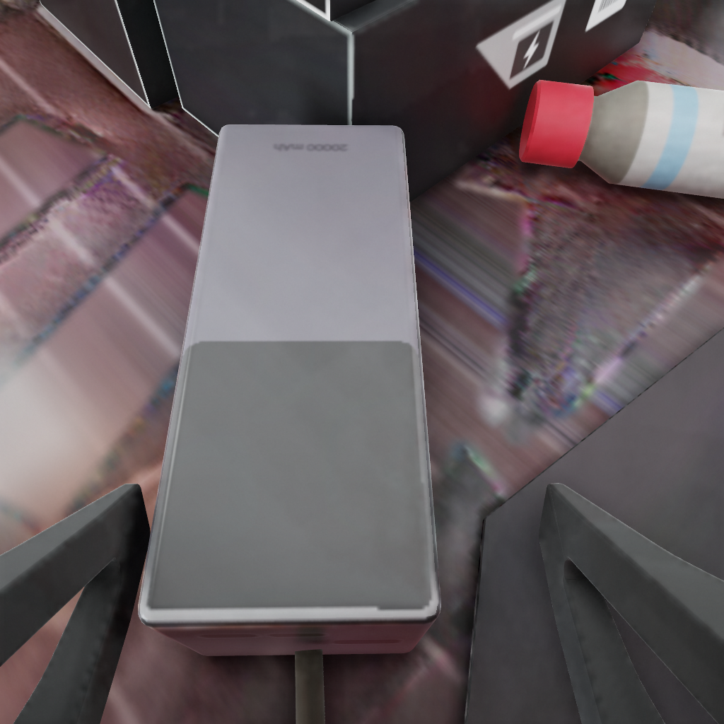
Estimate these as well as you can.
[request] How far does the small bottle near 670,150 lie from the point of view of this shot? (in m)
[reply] 0.200
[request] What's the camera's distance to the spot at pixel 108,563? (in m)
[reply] 0.103
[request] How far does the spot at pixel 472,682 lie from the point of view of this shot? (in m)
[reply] 0.135
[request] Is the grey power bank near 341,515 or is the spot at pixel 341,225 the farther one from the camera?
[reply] spot at pixel 341,225
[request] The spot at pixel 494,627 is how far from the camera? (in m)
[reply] 0.141
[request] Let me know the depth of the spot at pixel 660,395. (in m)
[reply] 0.175
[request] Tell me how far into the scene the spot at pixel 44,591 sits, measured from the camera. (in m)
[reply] 0.084
